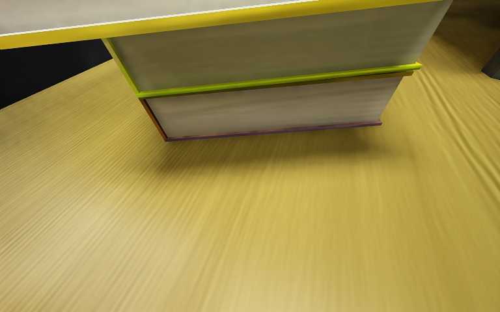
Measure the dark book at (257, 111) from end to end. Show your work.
True span ≈ 16.7 cm
Edge pixels: (153, 122), (390, 98)
Apparent span = sqrt((390 - 153)^2 + (122 - 98)^2) = 238 px
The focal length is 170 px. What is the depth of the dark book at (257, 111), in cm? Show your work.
Distance from the camera = focal length * true span / apparent span = 170 * 16.7 / 238 = 11.9 cm
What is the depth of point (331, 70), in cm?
10.1
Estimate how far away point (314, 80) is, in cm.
10.2
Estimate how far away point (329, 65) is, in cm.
9.9
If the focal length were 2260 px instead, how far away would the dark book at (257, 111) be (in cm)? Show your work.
Distance from the camera = focal length * true span / apparent span = 2260 * 16.7 / 238 = 158.6 cm
